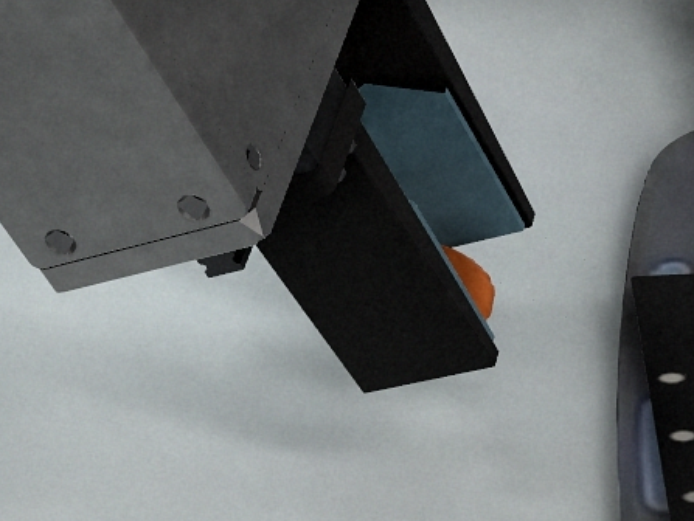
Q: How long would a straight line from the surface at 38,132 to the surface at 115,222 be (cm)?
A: Approximately 2.1 centimeters.
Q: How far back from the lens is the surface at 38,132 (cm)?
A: Approximately 38.3 centimeters.
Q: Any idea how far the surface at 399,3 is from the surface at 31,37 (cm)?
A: Approximately 11.7 centimeters.
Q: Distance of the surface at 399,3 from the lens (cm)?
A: Approximately 46.9 centimeters.
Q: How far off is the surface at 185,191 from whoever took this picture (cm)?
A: Approximately 38.4 centimeters.
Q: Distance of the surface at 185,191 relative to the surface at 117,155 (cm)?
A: Approximately 1.2 centimeters.
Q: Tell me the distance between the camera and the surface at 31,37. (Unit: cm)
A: Approximately 37.0 centimeters.
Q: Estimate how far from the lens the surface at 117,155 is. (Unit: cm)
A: Approximately 38.3 centimeters.
